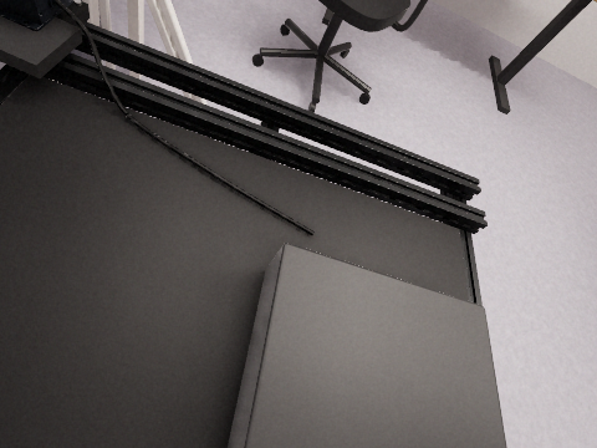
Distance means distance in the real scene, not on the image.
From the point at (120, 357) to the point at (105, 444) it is 71 mm.
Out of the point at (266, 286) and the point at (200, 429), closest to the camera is the point at (200, 429).
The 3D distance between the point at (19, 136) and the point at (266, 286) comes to 338 mm.
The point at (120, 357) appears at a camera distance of 333 mm.
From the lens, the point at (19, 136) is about 404 mm away.
